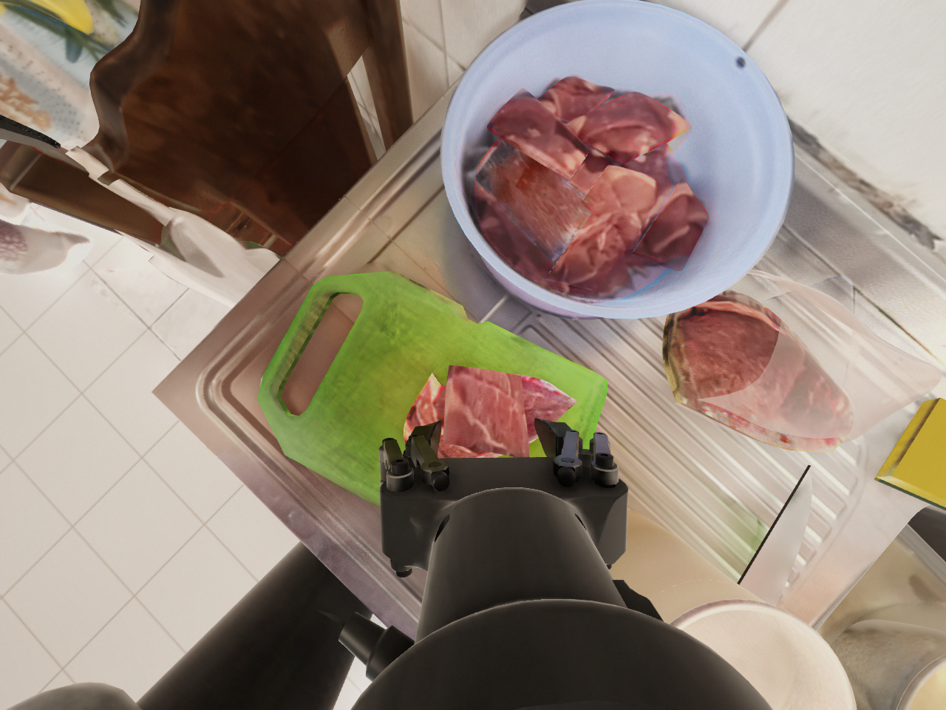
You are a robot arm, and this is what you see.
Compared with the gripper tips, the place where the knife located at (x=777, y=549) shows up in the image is lower.
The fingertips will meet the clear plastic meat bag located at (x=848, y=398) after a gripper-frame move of 27.8 centimeters to the right, 1.7 centimeters up and 0.6 centimeters forward.
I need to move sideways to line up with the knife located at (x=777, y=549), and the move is 25.9 centimeters to the right.
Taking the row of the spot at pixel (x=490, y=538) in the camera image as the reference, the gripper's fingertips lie above it.
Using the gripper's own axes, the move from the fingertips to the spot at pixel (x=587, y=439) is 9.3 centimeters to the right, 3.0 centimeters down and 4.7 centimeters forward.
